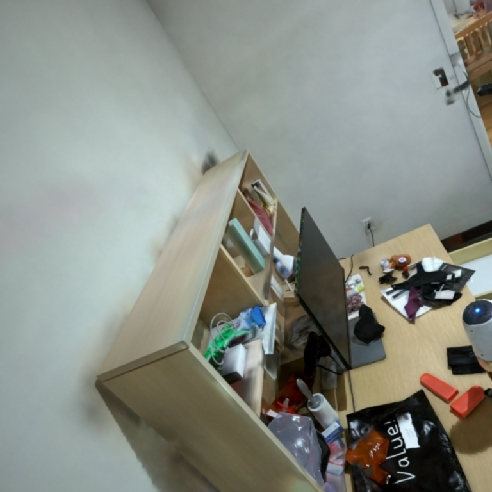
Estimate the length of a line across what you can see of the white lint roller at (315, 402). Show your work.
Real size ~ 6.4 cm
Endpoints: (308, 408), (324, 396)
Size in the image = sqrt((324 - 308)**2 + (408 - 396)**2) = 20 px
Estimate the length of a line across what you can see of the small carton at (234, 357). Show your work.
Real size ~ 10.0 cm
Endpoints: (230, 381), (237, 344)
Size in the image = sqrt((237 - 230)**2 + (381 - 344)**2) = 38 px
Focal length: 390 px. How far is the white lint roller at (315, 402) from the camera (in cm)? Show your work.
Depth = focal length * real size / size in the image = 390 * 6.4 / 20 = 124.8 cm
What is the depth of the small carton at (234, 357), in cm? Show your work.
Depth = focal length * real size / size in the image = 390 * 10.0 / 38 = 102.6 cm
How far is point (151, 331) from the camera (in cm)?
84.2
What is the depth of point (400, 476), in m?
1.048
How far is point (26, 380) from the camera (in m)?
0.710
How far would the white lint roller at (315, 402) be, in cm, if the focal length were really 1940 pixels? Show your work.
Depth = focal length * real size / size in the image = 1940 * 6.4 / 20 = 620.8 cm
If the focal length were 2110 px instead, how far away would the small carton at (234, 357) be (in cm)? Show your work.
Depth = focal length * real size / size in the image = 2110 * 10.0 / 38 = 555.3 cm
